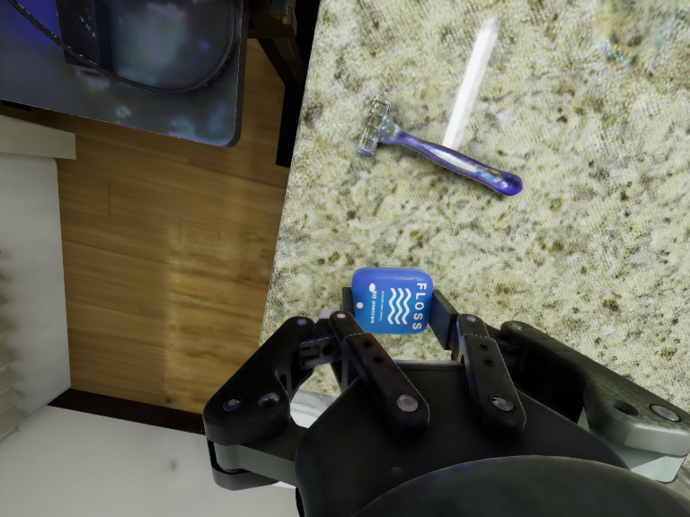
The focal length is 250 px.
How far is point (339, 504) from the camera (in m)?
0.051
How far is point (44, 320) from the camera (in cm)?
112.9
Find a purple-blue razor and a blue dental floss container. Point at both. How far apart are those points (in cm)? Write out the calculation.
Purple-blue razor: at (446, 159), depth ≈ 16.9 cm
Blue dental floss container: at (398, 313), depth ≈ 16.0 cm
Difference across the image ≈ 10.8 cm
Depth difference = 16.9 − 16.0 = 0.9 cm
Distance = √(difference across the image² + depth difference²) = √(10.8² + 0.9²) = 10.8 cm
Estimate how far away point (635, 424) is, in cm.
6.9
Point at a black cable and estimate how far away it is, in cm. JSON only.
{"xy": [230, 48], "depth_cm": 25.8}
